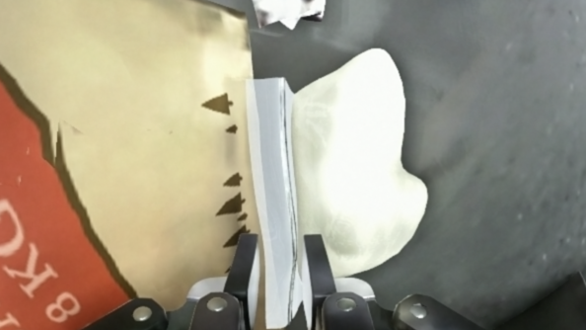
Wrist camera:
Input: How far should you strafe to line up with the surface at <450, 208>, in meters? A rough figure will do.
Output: 0.10 right
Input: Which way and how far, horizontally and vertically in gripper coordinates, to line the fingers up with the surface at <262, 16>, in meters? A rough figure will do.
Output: 0.01 left / 0.12 up
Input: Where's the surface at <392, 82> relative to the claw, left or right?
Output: right
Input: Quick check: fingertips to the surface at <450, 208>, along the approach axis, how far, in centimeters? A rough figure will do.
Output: 4
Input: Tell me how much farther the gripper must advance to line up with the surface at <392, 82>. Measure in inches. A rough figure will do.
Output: 2
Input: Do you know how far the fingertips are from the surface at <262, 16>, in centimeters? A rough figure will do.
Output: 16
